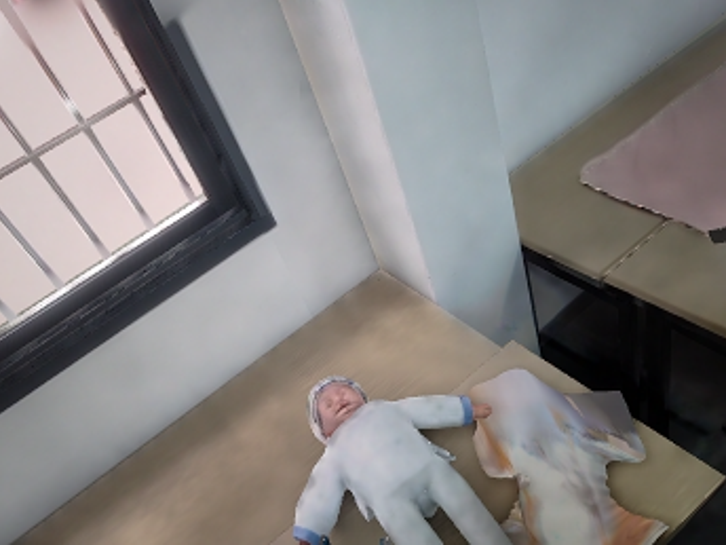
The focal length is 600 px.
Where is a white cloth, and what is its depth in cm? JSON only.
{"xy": [570, 510], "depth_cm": 91.8}
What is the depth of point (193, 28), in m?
1.03
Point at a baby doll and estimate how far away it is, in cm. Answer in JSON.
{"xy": [387, 465], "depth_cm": 97.6}
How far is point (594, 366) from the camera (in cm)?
191.3
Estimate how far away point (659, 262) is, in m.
1.22
